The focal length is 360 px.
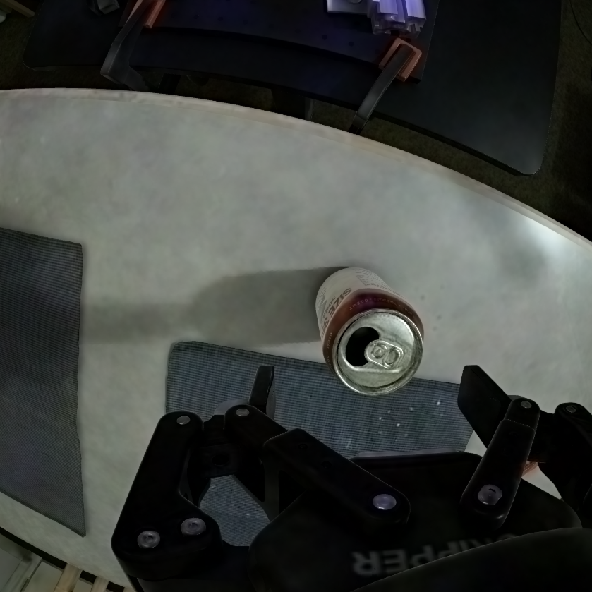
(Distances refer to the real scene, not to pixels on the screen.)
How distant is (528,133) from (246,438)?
390 millimetres

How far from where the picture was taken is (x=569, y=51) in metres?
0.86

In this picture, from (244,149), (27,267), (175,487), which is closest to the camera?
(175,487)

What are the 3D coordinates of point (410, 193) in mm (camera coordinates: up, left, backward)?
(91, -100, -300)

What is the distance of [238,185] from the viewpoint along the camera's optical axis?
301 mm

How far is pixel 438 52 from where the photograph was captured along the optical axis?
285 millimetres

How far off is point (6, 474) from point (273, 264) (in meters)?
0.54

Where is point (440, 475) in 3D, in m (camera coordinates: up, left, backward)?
(-0.046, -0.038, -0.080)

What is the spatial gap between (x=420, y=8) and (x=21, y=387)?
585mm

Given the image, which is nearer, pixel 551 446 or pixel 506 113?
pixel 551 446

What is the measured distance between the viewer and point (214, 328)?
0.33 m

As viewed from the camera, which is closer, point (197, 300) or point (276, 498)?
point (276, 498)

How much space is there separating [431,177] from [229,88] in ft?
2.93

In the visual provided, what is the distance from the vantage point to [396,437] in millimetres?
352

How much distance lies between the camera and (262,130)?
29.0cm

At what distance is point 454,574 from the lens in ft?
0.10

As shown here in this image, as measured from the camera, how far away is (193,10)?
267mm

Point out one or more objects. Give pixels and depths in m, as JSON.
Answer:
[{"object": "table mat", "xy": [29, 331], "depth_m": 0.333}]
